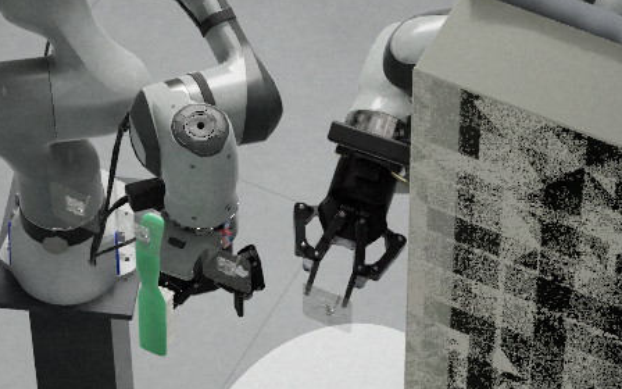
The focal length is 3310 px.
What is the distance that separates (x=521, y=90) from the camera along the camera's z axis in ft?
10.546

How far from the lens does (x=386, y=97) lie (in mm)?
3898

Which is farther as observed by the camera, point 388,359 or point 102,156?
point 102,156

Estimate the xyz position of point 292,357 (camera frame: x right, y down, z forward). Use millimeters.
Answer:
(-27, 239, 4848)

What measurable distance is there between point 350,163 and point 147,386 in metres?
1.548

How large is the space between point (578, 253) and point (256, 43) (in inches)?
92.93

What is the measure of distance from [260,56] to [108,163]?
0.355m

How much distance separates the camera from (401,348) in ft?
15.939

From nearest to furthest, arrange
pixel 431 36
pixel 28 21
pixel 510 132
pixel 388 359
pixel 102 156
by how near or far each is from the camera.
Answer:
pixel 510 132 → pixel 431 36 → pixel 28 21 → pixel 388 359 → pixel 102 156

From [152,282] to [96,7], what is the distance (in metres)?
2.207

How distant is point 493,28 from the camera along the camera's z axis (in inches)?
128.63

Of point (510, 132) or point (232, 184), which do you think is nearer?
point (510, 132)

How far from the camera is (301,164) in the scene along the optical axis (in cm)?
565.2

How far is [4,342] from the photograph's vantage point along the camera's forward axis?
5.411 meters

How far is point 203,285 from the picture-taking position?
398.6cm

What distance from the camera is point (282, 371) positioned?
15.852 feet

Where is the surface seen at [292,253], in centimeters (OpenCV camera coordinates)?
(-3.1, 9.9, 552.8)
